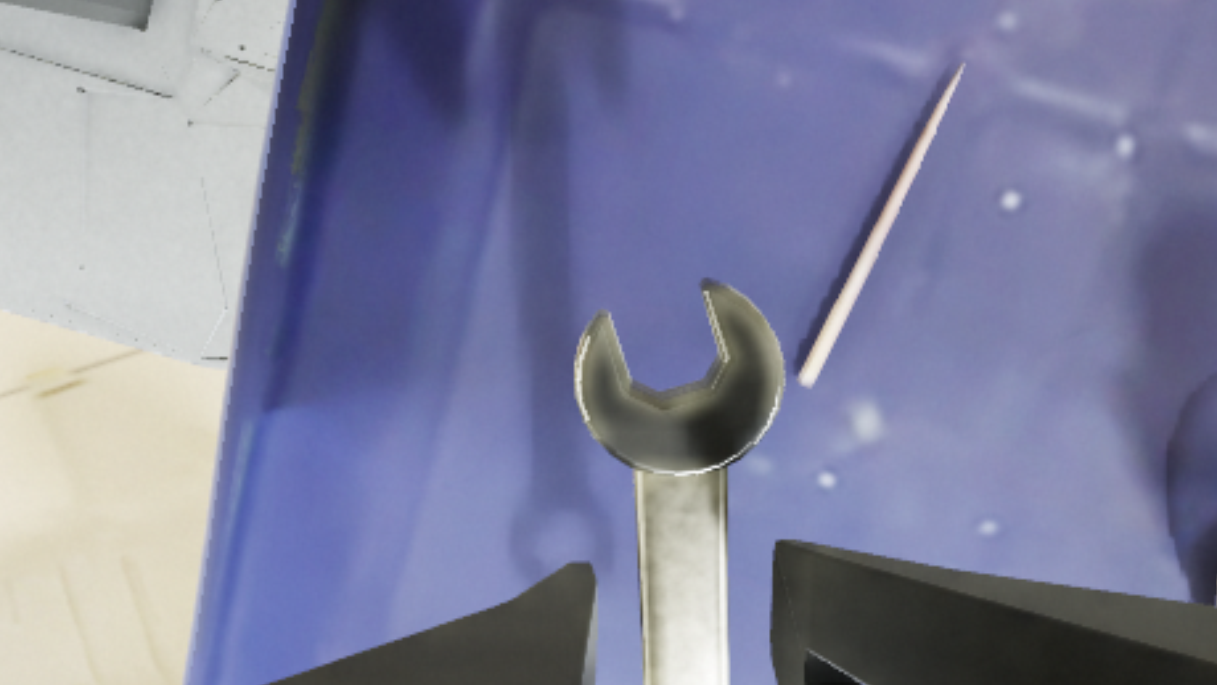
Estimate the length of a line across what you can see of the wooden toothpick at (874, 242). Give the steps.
Actual span: about 5.7 cm
Endpoints: (803, 385), (964, 63)
Span in the image = sqrt((964 - 803)^2 + (385 - 63)^2) = 360 px
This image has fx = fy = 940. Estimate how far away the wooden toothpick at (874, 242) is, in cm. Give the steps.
Depth = focal length * actual span / span in the image = 940 * 5.7 / 360 = 14.9 cm
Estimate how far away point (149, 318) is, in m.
0.58
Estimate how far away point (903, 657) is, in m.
0.07
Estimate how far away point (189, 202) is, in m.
0.57
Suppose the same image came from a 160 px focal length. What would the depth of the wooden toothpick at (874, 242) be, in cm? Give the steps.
Depth = focal length * actual span / span in the image = 160 * 5.7 / 360 = 2.5 cm
